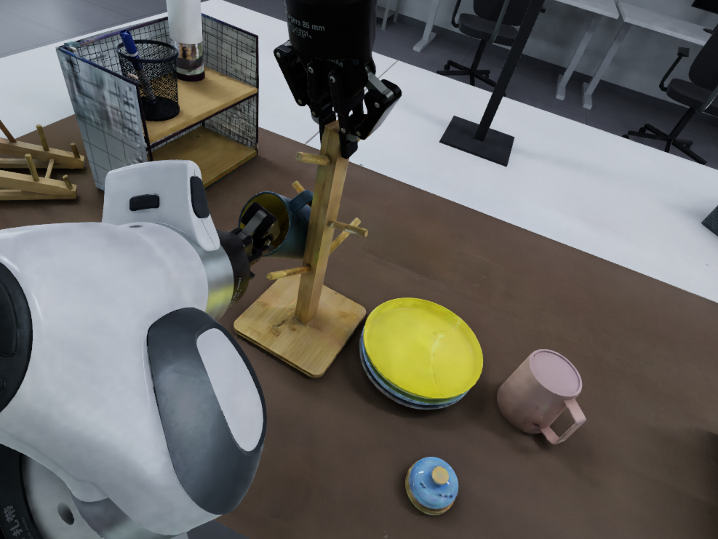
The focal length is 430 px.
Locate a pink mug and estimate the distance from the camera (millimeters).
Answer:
(522,406), 610 millimeters

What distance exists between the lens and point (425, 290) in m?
0.799

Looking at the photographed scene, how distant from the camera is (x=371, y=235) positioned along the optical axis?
2.891ft

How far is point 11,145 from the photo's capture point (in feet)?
2.556

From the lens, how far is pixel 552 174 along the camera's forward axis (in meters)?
1.233

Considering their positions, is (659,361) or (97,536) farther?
(659,361)

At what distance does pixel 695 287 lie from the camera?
978mm

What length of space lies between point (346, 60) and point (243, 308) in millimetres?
435

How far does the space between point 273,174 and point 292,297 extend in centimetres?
36.9

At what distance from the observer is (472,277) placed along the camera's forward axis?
2.791 ft

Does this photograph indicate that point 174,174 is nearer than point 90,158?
Yes

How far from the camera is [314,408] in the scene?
0.594 metres

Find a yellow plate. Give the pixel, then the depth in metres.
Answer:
[421,340], 0.679 metres

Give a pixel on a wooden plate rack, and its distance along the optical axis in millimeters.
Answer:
(43, 187), 751 millimeters

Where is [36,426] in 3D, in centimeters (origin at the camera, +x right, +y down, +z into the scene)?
(-12.8, 6.2, 17.1)

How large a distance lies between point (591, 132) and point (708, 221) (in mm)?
505

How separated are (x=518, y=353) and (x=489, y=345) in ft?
0.168

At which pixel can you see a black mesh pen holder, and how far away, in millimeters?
[169,108], 764 millimeters

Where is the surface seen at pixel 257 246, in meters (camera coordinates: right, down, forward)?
(-0.108, -0.025, 0.460)

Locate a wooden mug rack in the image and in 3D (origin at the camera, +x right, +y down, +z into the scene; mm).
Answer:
(305, 337), at (-82, 104, 659)

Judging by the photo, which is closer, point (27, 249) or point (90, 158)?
point (27, 249)

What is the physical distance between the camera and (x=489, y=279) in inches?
33.71
